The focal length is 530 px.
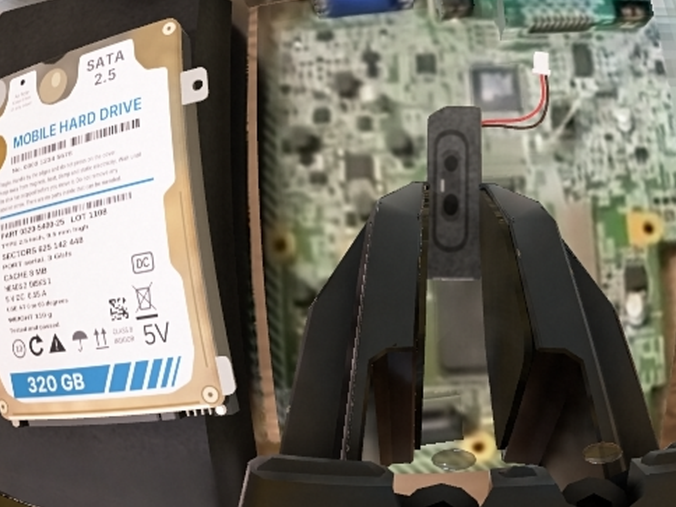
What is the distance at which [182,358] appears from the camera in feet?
0.382

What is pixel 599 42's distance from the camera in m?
0.137

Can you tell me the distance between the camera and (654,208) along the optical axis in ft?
0.430

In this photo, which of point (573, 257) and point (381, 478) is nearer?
point (381, 478)

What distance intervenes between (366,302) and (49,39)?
14.0cm

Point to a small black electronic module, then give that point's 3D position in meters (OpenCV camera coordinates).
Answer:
(453, 253), at (0.023, 0.000, 0.103)

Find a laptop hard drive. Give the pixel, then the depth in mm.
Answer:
[102,127], 124 mm

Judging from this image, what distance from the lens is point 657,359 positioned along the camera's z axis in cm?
12.8

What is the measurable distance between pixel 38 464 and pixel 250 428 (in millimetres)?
67

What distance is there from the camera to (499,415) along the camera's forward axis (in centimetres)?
7.5

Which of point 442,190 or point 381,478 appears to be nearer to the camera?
point 381,478

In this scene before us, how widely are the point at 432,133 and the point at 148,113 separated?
0.226 feet

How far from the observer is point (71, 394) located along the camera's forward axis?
0.395 ft

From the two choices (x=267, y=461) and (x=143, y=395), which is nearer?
(x=267, y=461)

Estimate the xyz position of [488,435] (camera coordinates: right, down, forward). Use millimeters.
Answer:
(39, 50, 136)

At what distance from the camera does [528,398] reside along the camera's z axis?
0.063m

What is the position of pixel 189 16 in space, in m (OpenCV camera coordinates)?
(-0.043, -0.064, 0.133)

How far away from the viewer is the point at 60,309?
0.401 feet

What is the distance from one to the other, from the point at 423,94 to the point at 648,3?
0.076m
